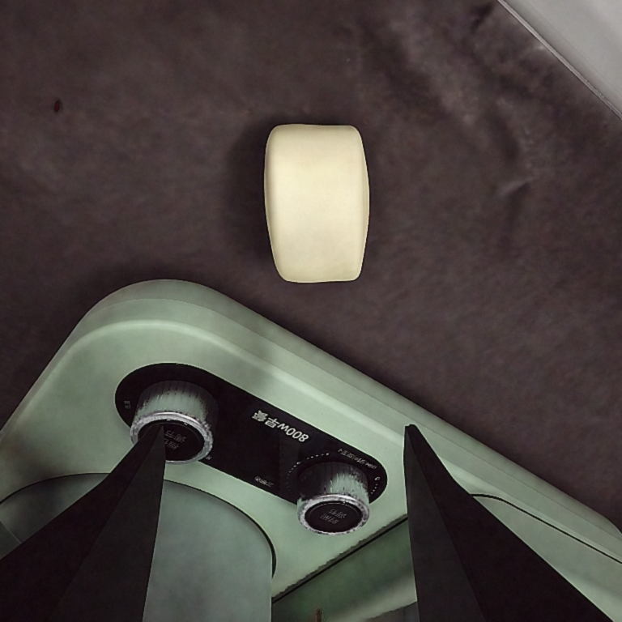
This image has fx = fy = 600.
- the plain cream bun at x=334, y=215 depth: 21.1 centimeters
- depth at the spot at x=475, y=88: 22.6 centimeters
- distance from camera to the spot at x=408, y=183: 25.1 centimeters
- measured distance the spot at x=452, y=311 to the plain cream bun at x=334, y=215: 10.8 centimeters
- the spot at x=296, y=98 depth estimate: 22.8 centimeters
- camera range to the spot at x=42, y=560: 11.5 centimeters
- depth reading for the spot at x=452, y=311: 29.4 centimeters
